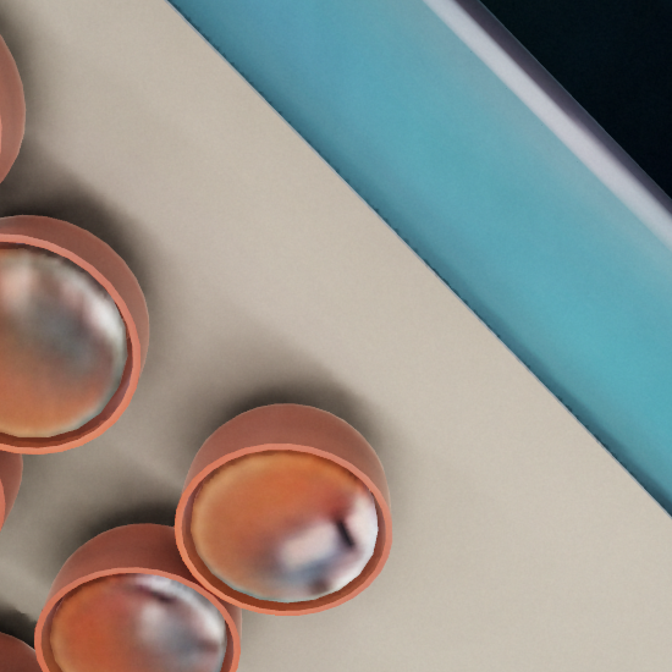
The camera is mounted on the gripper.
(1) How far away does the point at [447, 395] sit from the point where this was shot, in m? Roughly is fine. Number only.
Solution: 0.27
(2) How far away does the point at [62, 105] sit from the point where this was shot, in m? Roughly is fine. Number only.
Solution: 0.24
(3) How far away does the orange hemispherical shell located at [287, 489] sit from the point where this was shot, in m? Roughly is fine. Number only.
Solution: 0.24
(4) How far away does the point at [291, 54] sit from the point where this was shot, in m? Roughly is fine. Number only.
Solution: 0.24
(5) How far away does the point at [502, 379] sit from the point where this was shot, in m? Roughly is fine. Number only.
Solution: 0.27
